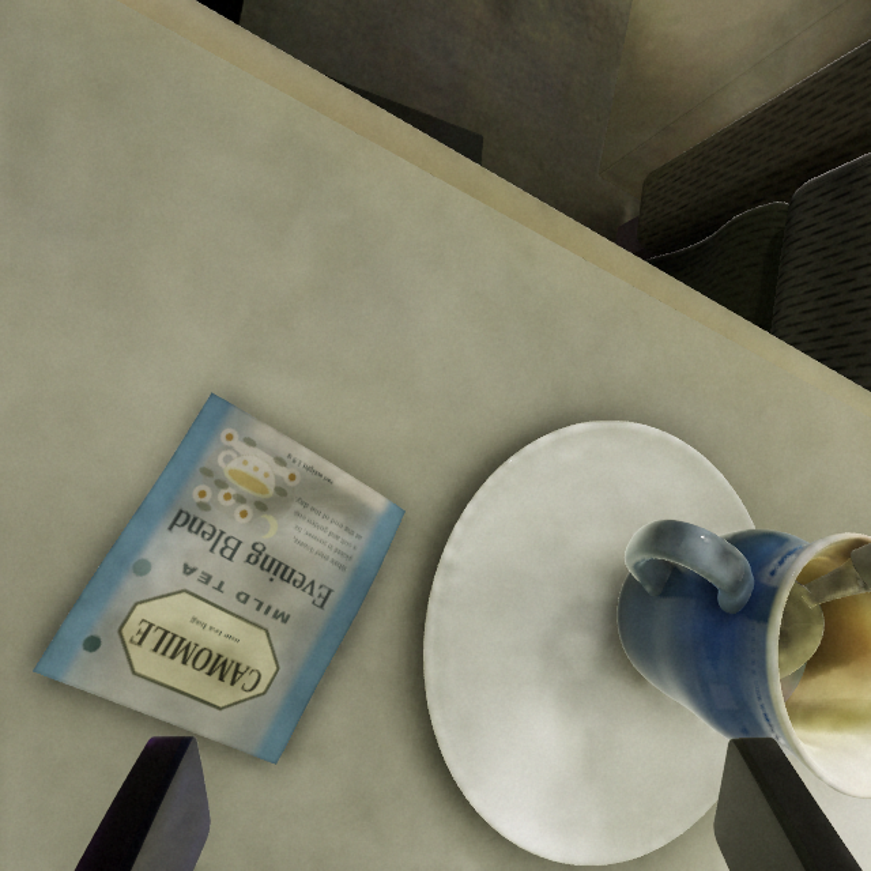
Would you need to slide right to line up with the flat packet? No.
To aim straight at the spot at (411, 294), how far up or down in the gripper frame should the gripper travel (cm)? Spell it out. Up: seven centimetres.
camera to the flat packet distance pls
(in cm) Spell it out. Sixteen centimetres.
